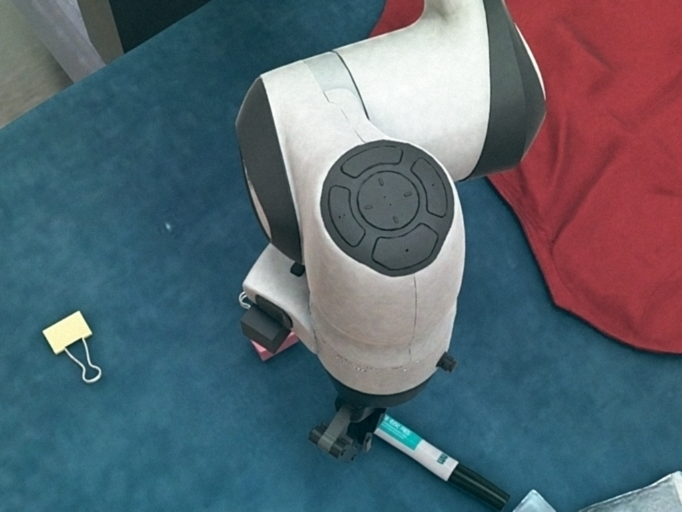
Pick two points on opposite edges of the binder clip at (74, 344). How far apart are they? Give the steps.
Real size ~ 5.7 cm
Edge pixels: (60, 320), (95, 381)
Size in pixels = sqrt((95 - 60)**2 + (381 - 320)**2) = 70 px
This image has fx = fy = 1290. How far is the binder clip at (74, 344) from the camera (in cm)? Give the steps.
Depth = focal length * real size / size in pixels = 1290 * 5.7 / 70 = 105.0 cm
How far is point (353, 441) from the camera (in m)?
0.91
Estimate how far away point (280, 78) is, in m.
0.73
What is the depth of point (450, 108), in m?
0.72
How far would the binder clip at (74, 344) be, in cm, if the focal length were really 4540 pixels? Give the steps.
Depth = focal length * real size / size in pixels = 4540 * 5.7 / 70 = 369.7 cm
